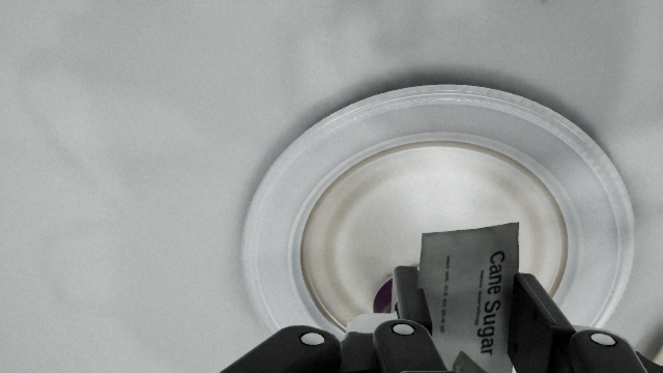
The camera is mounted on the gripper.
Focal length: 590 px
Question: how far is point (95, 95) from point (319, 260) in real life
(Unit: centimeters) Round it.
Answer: About 13cm

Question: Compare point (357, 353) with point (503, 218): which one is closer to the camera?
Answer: Point (357, 353)

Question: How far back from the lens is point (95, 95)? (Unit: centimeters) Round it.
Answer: About 27cm

